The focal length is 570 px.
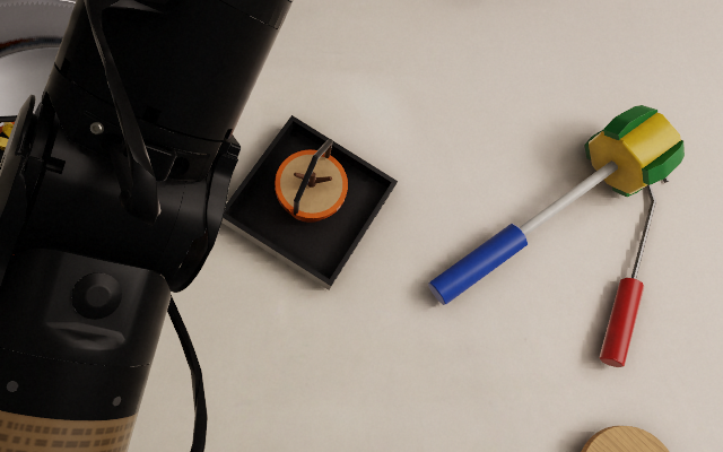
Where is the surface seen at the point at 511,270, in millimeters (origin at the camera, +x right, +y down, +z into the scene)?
(127, 38, 488)

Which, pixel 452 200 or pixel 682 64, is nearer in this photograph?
pixel 452 200

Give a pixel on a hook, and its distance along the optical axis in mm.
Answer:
(618, 322), 469 mm

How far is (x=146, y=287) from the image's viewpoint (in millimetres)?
180

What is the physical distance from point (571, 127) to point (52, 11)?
45.5cm

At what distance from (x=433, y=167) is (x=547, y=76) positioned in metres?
0.152

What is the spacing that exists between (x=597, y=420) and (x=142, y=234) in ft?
1.358

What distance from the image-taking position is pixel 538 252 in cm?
49.6

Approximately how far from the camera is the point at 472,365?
461 mm

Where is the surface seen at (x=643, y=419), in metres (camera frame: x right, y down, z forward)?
(0.230, 0.158, 0.468)

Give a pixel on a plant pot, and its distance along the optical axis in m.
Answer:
(316, 198), 0.440 m

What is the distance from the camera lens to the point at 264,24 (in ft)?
0.556

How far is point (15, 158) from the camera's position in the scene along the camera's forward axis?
0.521ft

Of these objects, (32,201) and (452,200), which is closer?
(32,201)

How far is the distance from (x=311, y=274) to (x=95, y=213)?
0.922 ft

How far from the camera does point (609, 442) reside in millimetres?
438

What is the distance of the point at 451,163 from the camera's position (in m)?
0.508

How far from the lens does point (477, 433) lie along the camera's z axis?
447 millimetres
